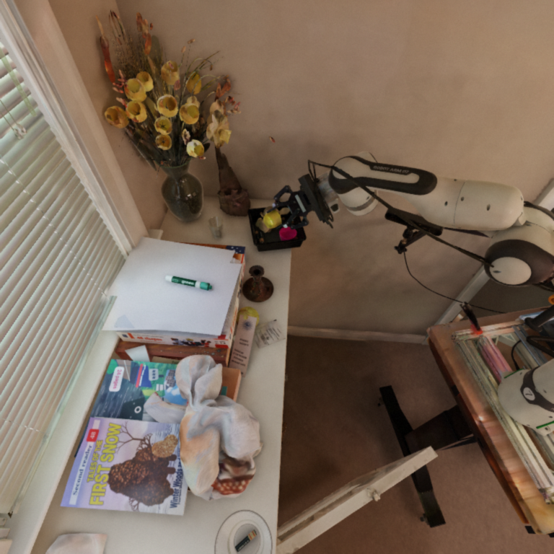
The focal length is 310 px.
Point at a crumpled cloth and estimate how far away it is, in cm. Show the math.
Location: (221, 459)
Endpoints: (176, 370), (243, 490)
Apparent size = √((243 - 176)² + (490 - 370)²) = 137 px
Actual size ≈ 27.3 cm
Depth = focal length × actual size / apparent size = 310 × 27.3 / 137 = 61.8 cm
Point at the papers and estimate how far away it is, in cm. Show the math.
Location: (189, 311)
Endpoints: (113, 282), (232, 300)
Apparent size = √((232 - 113)² + (300 - 282)²) = 120 px
Actual size ≈ 31.0 cm
Depth = focal length × actual size / apparent size = 310 × 31.0 / 120 = 80.1 cm
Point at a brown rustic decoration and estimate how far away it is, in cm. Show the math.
Location: (231, 192)
Endpoints: (225, 155), (237, 216)
Apparent size = √((237 - 225)² + (216 - 155)²) = 62 px
Actual size ≈ 21.8 cm
Depth = focal length × actual size / apparent size = 310 × 21.8 / 62 = 109.0 cm
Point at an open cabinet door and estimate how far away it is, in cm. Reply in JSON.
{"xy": [326, 510], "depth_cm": 90.6}
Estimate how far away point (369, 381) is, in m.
1.862
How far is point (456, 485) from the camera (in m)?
1.559
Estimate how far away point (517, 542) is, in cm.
143.0
